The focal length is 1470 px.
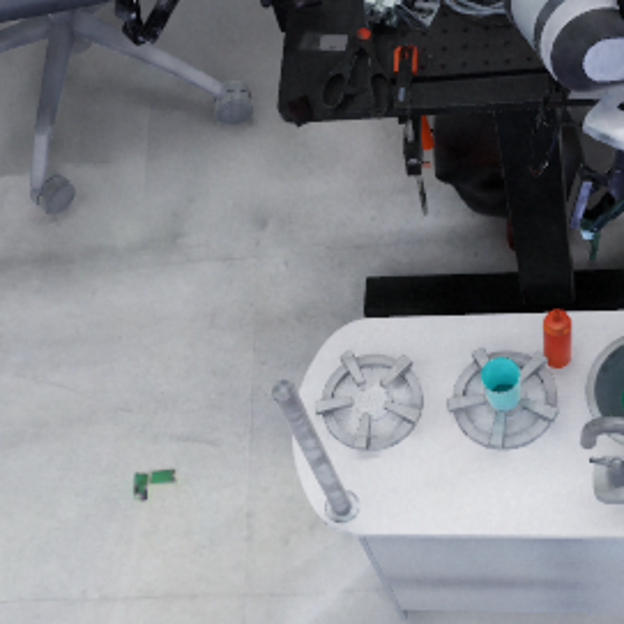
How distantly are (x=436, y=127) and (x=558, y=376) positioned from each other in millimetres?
545

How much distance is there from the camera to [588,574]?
6.336ft

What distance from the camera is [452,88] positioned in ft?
5.851

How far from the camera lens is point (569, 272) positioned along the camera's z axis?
2271mm

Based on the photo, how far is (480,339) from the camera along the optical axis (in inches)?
75.10

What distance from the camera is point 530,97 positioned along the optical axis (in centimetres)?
175.5

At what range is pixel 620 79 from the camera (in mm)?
1409

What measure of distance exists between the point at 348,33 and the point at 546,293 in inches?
26.00

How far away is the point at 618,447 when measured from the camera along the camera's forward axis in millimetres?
1805

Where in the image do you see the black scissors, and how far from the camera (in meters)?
[364,44], 1.827 meters

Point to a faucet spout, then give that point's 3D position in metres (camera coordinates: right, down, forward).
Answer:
(592, 429), at (0.317, 0.133, 1.665)

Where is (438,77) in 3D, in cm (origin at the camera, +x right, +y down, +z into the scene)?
(15.0, -27.8, 178.5)

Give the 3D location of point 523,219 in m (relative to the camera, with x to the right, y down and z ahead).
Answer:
(0.304, -0.131, 2.143)

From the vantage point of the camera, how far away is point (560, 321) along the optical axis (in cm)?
179.2

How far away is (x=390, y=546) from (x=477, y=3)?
68.5 cm
